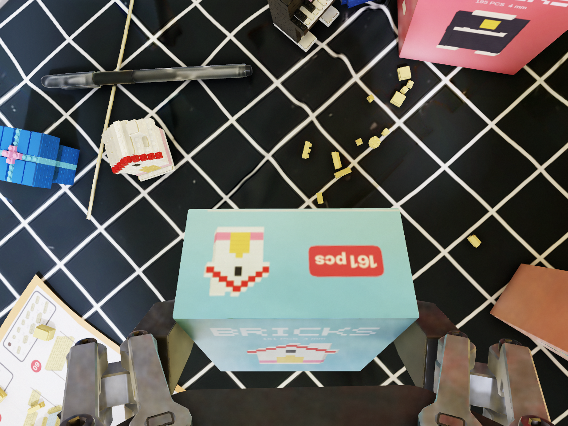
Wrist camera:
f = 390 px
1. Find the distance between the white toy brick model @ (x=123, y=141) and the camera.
About 24.7 centimeters.
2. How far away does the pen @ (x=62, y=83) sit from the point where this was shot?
About 28.6 centimeters.
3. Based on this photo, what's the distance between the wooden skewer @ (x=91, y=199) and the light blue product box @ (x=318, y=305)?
About 23.2 centimeters.
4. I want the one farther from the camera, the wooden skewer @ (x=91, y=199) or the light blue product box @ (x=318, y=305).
The wooden skewer.
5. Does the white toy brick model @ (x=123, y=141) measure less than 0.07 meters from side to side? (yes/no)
Yes.
